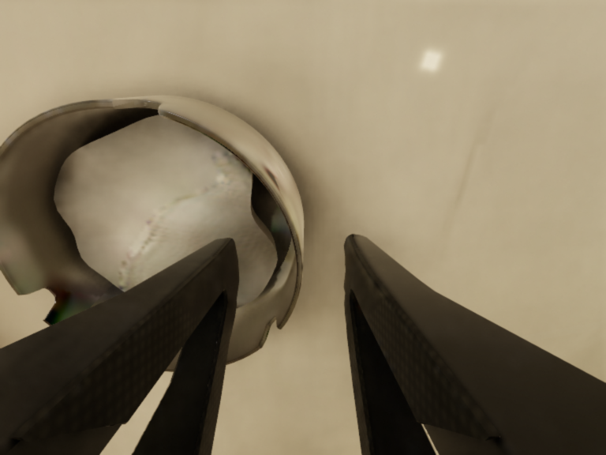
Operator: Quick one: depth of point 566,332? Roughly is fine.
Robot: 13 centimeters.
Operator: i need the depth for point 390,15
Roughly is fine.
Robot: 8 centimeters.
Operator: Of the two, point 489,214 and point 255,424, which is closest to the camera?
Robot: Point 489,214.
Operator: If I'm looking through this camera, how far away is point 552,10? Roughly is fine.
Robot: 8 centimeters.
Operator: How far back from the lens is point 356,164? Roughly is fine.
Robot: 10 centimeters.
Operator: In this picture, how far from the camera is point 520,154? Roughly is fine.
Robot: 9 centimeters.
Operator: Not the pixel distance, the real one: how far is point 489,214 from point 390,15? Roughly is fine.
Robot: 7 centimeters.
